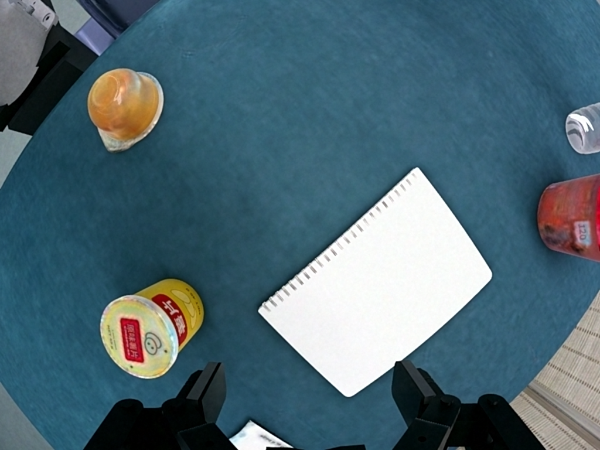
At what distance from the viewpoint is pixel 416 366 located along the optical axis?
29.4 cm

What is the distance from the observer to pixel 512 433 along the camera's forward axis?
63mm

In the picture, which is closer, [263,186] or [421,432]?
[421,432]

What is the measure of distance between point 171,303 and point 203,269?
0.199 ft

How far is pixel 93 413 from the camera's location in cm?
29.4

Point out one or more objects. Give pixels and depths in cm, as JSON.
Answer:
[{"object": "white spiral notebook", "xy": [327, 318], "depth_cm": 28.3}, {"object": "orange jelly cup", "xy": [137, 111], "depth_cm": 25.4}]

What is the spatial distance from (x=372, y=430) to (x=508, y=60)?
498 mm

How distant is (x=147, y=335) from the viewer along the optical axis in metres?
0.202

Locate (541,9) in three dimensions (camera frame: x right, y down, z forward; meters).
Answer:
(0.388, -0.346, 0.280)

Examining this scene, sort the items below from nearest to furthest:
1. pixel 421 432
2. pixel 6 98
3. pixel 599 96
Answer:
pixel 421 432 < pixel 6 98 < pixel 599 96

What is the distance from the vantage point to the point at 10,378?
292 mm

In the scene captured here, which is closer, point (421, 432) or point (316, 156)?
point (421, 432)

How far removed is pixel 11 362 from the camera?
11.45 inches

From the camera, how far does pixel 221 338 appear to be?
11.46 inches

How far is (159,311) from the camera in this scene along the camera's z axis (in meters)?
0.205

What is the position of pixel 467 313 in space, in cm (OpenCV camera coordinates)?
(18.9, 10.0, 29.3)

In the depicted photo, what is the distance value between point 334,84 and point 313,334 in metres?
0.254

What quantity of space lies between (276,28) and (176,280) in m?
0.290
